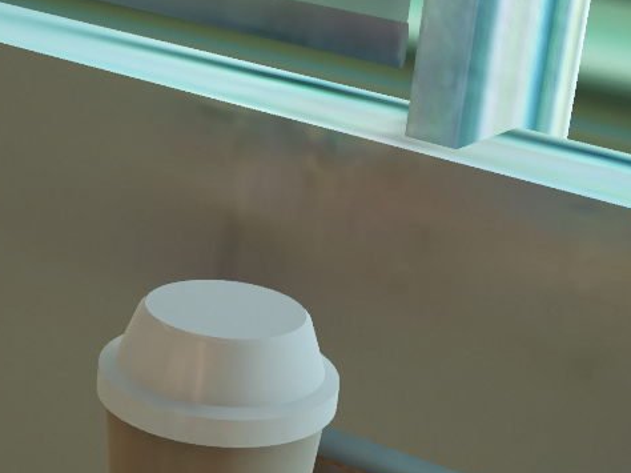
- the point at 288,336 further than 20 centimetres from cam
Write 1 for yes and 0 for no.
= 1
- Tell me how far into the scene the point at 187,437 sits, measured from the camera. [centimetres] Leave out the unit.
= 46.1
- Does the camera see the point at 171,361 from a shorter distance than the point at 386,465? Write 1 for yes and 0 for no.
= 1
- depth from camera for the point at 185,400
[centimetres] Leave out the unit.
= 46.4
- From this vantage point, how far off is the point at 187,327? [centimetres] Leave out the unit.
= 47.1
